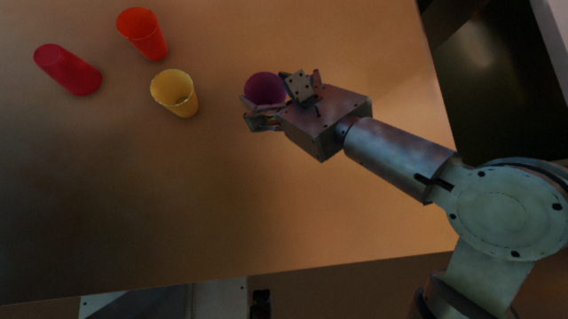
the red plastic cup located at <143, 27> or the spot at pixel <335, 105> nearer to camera the spot at pixel <335, 105>
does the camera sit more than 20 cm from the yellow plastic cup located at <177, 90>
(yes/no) yes
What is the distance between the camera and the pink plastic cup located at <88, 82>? approx. 47 cm
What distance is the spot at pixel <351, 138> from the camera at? approx. 21 cm
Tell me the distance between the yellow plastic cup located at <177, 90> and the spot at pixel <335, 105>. approx. 38 cm
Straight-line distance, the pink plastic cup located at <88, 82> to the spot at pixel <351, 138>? approx. 56 cm
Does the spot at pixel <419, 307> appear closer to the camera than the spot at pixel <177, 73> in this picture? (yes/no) yes
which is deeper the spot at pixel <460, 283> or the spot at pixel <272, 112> the spot at pixel <272, 112>
